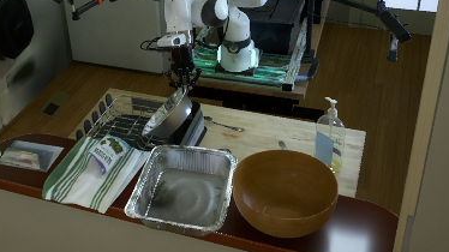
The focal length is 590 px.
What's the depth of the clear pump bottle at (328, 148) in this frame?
That's 1.93 m.
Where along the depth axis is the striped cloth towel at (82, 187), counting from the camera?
Somewhere near 1.73 m.
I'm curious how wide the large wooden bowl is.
Best guess: 0.28 m.
